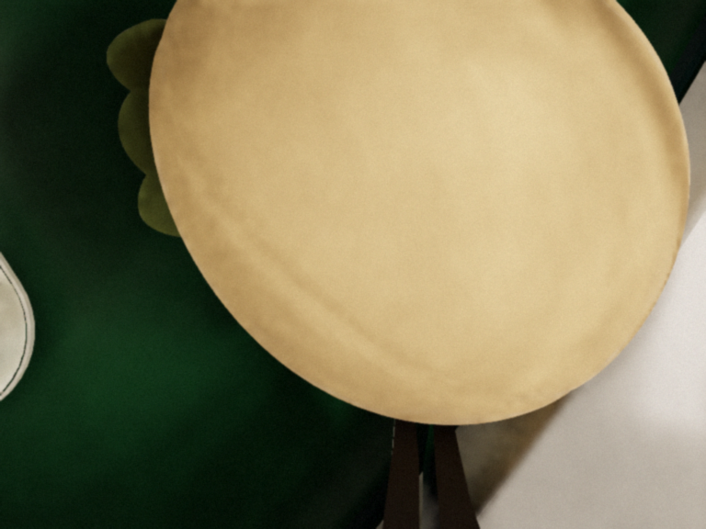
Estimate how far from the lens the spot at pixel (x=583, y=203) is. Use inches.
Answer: 2.7 inches
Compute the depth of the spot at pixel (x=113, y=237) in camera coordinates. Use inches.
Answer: 5.5 inches
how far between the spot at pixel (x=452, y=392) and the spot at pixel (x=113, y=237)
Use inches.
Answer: 3.8 inches
